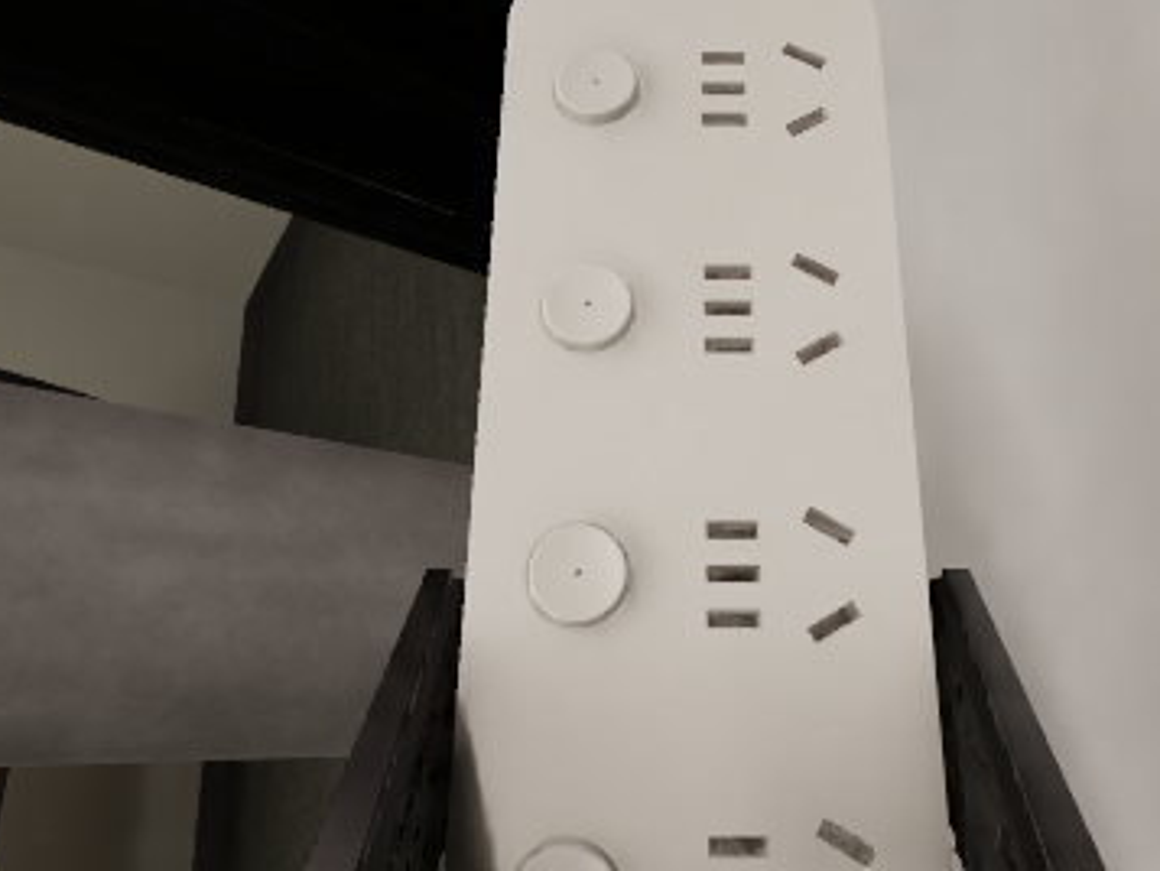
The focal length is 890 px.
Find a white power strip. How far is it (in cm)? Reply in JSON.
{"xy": [651, 586], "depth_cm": 12.8}
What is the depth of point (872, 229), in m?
0.15
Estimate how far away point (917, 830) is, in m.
0.12
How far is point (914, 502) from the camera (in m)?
0.13
